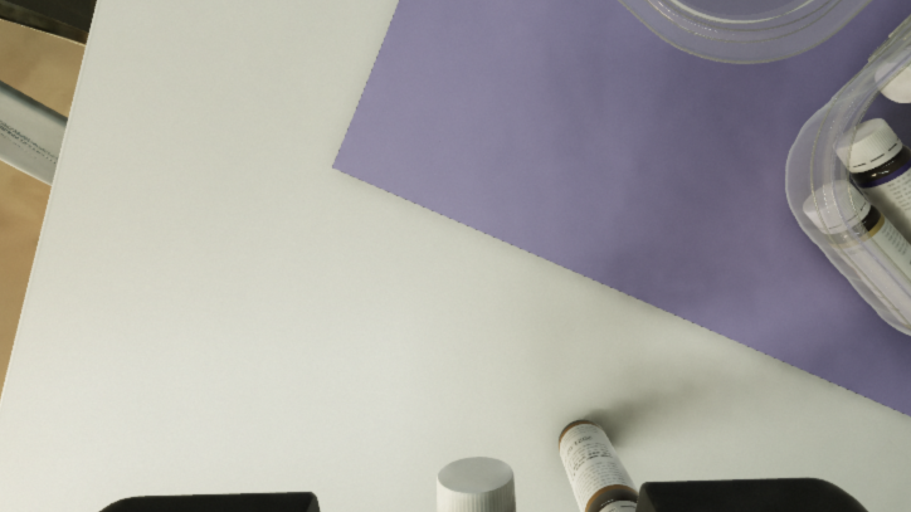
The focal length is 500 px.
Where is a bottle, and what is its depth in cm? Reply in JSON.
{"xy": [590, 466], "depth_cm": 20.2}
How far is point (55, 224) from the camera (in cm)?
22.5
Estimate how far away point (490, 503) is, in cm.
12.7
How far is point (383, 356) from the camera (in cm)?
23.6
